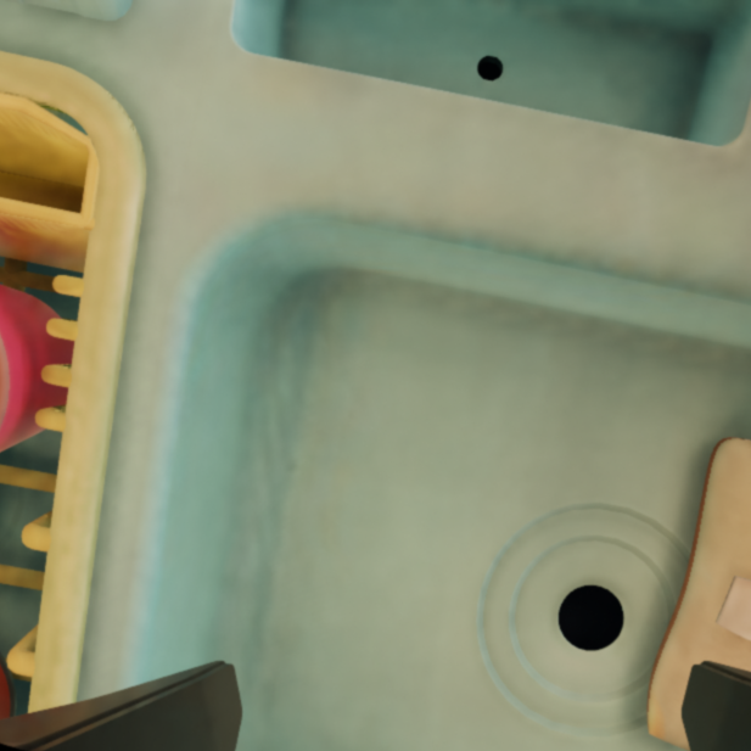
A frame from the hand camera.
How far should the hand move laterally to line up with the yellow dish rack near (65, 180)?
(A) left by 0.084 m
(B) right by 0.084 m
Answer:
(A)
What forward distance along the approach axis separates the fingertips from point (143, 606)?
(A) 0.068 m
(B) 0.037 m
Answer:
(B)
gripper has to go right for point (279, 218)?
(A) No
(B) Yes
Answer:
(A)
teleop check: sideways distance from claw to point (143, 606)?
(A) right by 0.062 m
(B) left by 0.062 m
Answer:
(B)
